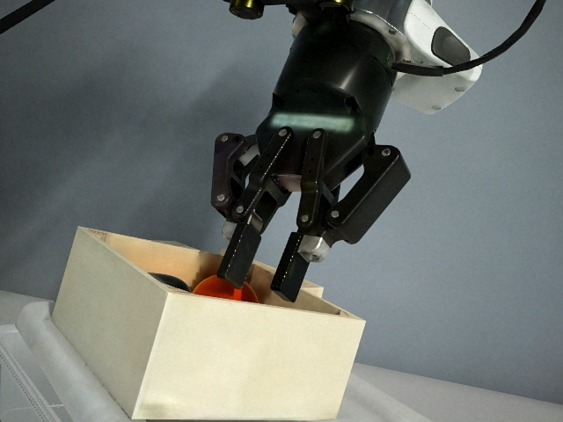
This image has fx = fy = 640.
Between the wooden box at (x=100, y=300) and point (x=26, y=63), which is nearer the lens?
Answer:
The wooden box at (x=100, y=300).
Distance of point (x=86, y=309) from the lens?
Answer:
~0.360 m.
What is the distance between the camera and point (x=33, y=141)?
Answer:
~0.822 m.
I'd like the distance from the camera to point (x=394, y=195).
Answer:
~0.388 m.
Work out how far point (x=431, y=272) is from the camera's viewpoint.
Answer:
~0.883 m.
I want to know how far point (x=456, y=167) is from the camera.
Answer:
~0.868 m.
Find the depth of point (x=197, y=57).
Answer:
~0.826 m.
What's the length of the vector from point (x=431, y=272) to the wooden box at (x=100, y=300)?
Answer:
~0.616 m.
